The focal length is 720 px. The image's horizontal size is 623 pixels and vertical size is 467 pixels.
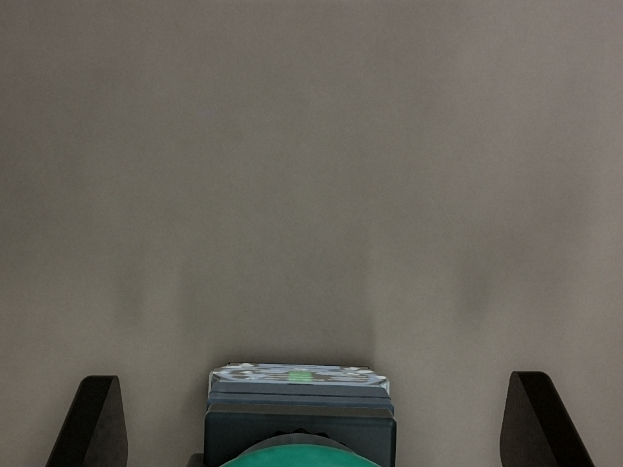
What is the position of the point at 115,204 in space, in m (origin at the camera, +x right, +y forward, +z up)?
(-0.046, 0.166, 0.007)

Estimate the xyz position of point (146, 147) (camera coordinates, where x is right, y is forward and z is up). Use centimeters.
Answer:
(-3.8, 16.6, 2.0)

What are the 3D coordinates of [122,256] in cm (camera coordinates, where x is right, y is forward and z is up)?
(-4.4, 16.6, -0.5)

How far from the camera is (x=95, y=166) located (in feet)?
0.544

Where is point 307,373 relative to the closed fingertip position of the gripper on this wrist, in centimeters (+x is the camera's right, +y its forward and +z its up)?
(-0.1, 1.0, 0.0)

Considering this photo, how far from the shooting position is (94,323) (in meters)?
0.167

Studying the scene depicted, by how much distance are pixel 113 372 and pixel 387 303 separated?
0.216ft

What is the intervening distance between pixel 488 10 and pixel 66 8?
3.83 inches

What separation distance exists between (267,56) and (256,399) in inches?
3.11

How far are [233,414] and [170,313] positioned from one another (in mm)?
49

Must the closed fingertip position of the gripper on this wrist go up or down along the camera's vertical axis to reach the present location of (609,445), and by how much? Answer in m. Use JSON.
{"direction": "down", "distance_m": 0.019}

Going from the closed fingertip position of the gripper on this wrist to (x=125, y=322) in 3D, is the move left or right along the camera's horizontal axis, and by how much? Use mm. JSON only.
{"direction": "left", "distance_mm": 44}

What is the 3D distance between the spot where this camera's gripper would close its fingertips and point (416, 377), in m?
0.034

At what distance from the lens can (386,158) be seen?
0.550 feet

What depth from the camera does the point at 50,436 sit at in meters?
0.167

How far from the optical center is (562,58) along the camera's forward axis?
168 millimetres

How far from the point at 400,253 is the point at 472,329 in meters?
0.025

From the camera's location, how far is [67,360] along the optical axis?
167 mm

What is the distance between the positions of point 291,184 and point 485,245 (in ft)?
0.155

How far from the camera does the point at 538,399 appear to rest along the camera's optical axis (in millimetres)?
124

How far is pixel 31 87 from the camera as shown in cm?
16.5

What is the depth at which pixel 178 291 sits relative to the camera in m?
0.167
